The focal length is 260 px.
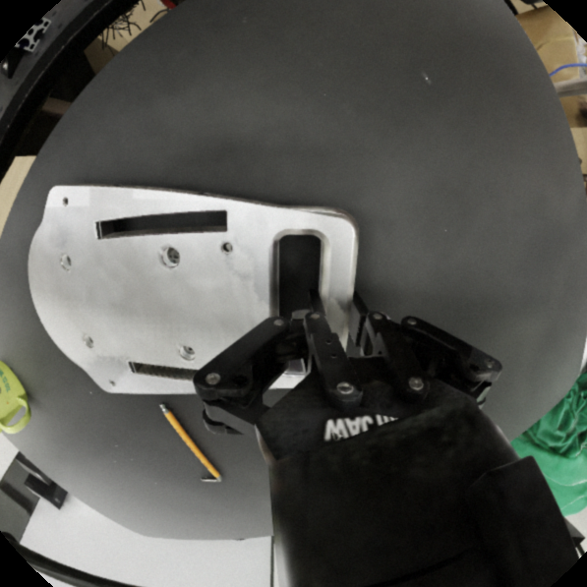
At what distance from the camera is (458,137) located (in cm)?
14.0

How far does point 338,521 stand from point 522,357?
322 mm

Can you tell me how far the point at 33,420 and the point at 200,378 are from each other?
1.737 feet

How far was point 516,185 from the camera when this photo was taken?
0.150 m

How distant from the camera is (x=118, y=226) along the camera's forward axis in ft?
0.535

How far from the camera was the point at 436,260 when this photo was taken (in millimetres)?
176

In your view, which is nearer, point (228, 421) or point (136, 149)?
point (228, 421)

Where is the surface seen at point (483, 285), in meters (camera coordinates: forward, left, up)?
(0.184, -0.162, 0.007)

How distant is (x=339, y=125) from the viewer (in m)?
0.142

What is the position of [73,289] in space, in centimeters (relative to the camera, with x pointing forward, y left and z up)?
(15.7, 17.4, 0.4)

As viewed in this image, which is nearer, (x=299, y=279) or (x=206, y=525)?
(x=299, y=279)

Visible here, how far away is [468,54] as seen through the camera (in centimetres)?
11.0

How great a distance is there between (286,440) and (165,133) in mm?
187

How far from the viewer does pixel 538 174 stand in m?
0.143

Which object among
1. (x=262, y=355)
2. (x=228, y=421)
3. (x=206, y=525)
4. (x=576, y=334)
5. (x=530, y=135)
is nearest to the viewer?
(x=228, y=421)

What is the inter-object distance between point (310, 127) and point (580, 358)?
514mm

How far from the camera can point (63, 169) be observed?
0.141 metres
